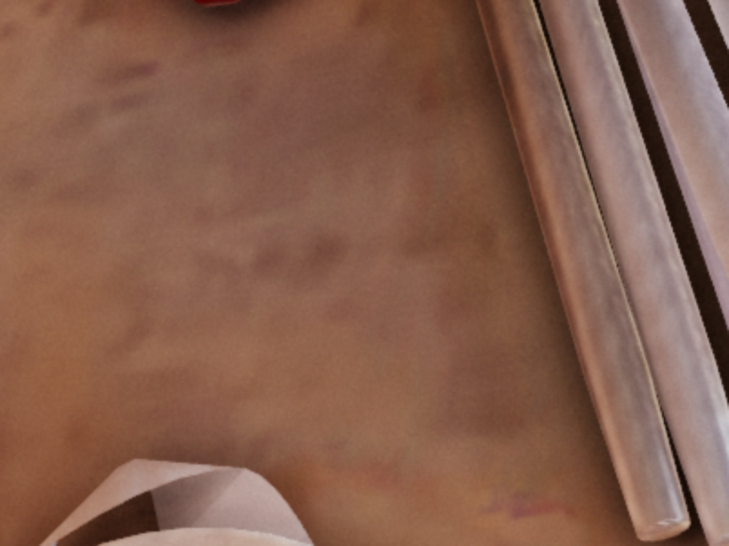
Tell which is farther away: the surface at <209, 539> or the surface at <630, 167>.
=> surface at <630, 167>
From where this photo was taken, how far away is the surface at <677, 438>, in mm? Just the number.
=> 217
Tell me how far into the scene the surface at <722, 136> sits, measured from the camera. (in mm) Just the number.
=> 230
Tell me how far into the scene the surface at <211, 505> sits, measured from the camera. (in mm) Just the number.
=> 231
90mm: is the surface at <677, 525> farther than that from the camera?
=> Yep
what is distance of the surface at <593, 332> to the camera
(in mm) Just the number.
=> 228
